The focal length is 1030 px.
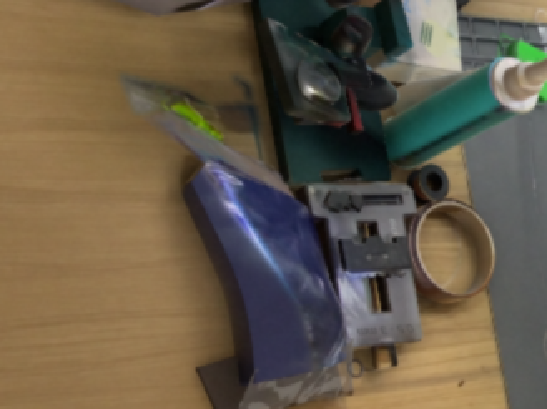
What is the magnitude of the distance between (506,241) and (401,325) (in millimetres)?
152

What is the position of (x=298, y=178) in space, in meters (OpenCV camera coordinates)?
(0.019, -0.020, 0.798)

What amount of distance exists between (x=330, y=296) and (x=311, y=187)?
0.299 ft

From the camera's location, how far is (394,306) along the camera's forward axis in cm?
80.4

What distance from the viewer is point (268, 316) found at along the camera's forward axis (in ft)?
2.399

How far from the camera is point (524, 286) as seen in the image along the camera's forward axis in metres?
0.892

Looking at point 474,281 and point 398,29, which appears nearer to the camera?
point 398,29

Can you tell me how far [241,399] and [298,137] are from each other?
0.679 ft

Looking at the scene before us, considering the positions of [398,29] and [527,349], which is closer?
[398,29]

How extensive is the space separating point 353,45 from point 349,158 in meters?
0.114

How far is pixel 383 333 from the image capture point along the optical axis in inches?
31.20

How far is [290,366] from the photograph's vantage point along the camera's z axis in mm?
732

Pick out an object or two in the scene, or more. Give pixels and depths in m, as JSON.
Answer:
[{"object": "dark green fixture", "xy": [316, 57], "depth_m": 0.745}]

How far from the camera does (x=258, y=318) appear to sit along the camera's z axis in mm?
728

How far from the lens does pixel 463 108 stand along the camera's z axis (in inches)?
30.37

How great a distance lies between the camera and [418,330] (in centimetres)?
80.8

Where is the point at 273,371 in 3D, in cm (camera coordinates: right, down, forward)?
(0.0, 11.6, 72.6)
